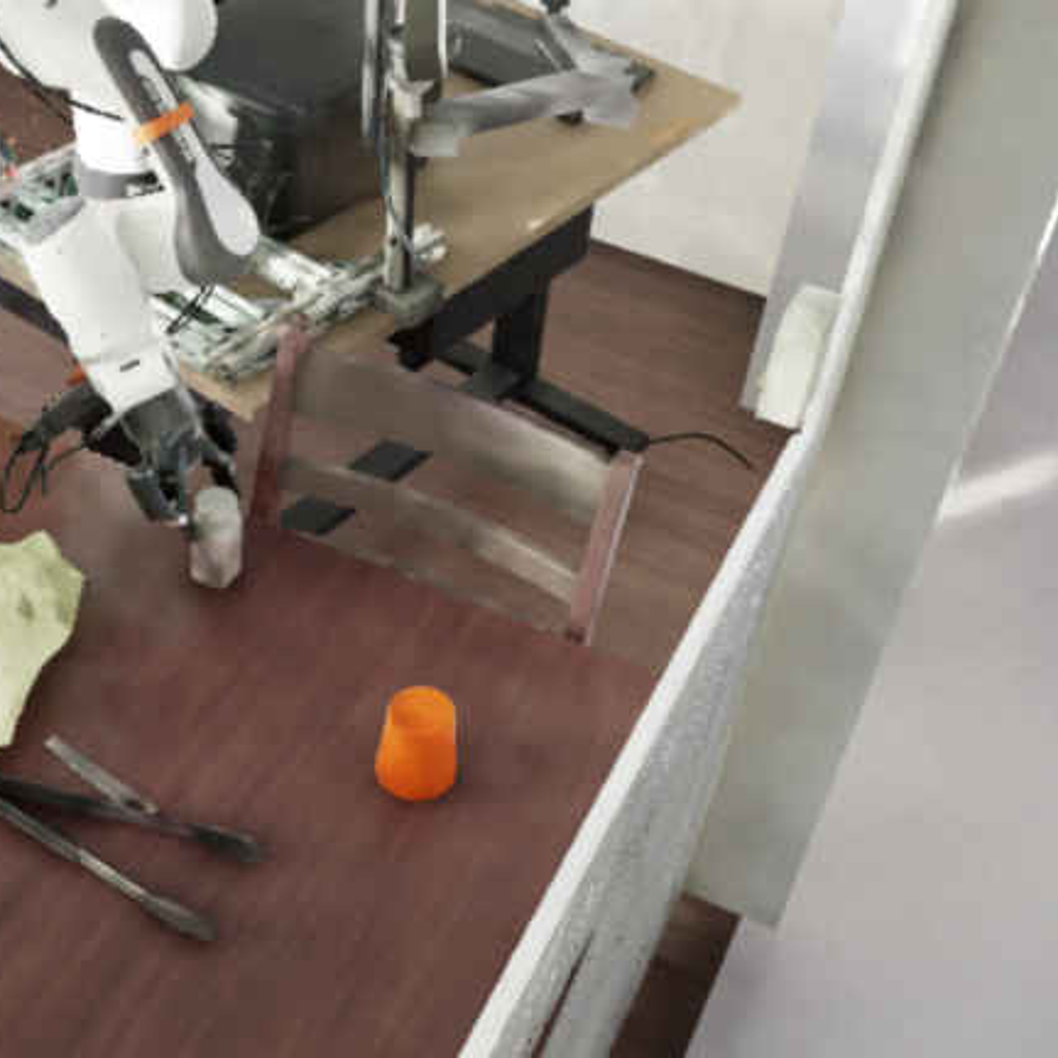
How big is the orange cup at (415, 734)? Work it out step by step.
Physical span ≈ 10.6 cm
Edge pixels: (415, 688), (415, 800)
Span in pixels = 800 - 688 = 112 px
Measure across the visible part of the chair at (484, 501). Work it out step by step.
Physical span ≈ 41.9 cm
Edge pixels: (264, 419), (614, 550)
Span in pixels = √((614 - 264)² + (550 - 419)²) = 374 px
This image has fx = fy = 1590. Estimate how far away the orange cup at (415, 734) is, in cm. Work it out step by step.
Distance = focal length · physical span / span in pixels = 1590 · 10.6 / 112 = 150.5 cm
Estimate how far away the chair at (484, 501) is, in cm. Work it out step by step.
Distance = focal length · physical span / span in pixels = 1590 · 41.9 / 374 = 178.1 cm
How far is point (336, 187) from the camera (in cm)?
219.0
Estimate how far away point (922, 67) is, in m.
1.439
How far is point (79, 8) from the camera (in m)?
1.442
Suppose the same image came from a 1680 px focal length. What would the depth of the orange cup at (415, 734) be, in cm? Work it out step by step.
Distance = focal length · physical span / span in pixels = 1680 · 10.6 / 112 = 159.0 cm
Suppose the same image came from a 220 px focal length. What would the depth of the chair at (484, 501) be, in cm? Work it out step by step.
Distance = focal length · physical span / span in pixels = 220 · 41.9 / 374 = 24.6 cm
